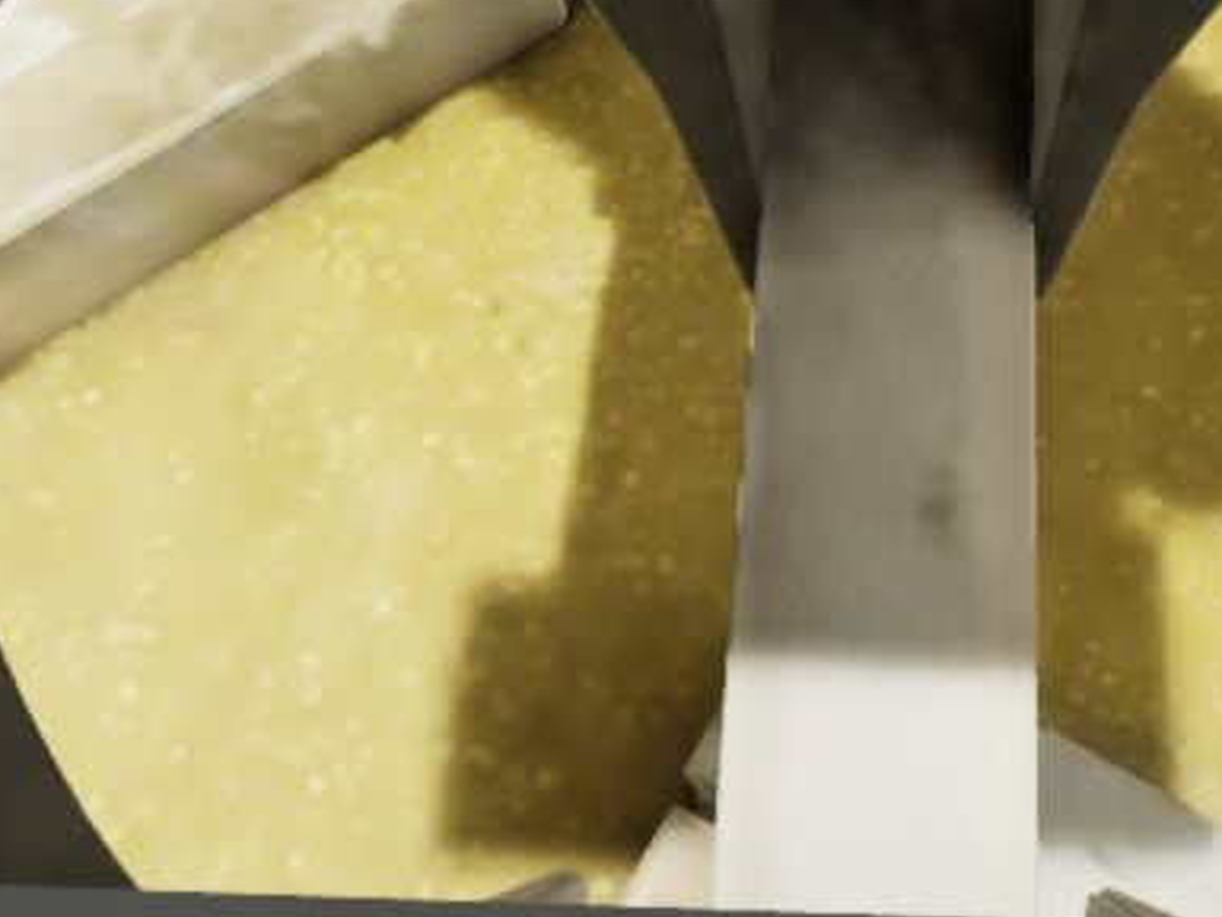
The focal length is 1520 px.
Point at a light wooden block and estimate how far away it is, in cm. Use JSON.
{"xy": [816, 778], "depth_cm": 12.6}
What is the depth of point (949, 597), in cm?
13.1
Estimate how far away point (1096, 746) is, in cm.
21.1
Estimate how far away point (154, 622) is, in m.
0.22
